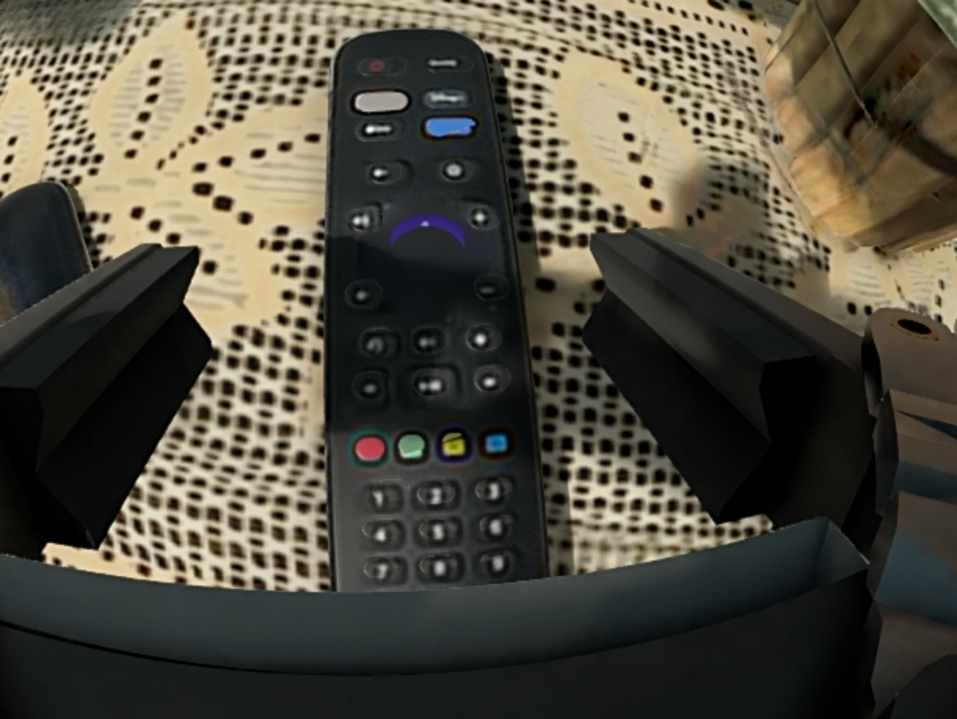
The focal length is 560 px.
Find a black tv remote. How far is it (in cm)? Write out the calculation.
Location: (433, 333)
Edge pixels: (323, 314), (525, 302)
Span in the image = sqrt((525 - 323)^2 + (314 - 302)^2) = 202 px
Real span ≈ 5.0 cm
Distance = focal length * real span / span in the image = 560 * 5.0 / 202 = 13.9 cm
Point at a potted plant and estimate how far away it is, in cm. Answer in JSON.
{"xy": [912, 46], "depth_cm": 9.7}
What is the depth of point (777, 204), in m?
0.165
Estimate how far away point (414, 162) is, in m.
0.146
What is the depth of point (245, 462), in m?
0.138
